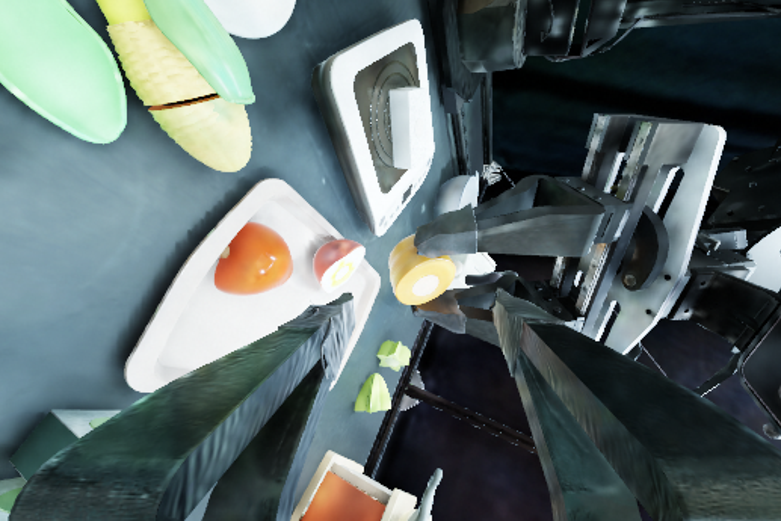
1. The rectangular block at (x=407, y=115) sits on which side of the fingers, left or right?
left
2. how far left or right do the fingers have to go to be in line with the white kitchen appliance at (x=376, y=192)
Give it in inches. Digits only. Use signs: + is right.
-2
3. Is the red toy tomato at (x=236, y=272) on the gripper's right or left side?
left
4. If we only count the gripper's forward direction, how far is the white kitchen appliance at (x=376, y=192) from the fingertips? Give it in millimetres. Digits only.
183
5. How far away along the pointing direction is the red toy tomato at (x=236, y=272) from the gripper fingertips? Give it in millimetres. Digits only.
61
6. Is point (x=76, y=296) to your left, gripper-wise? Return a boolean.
True
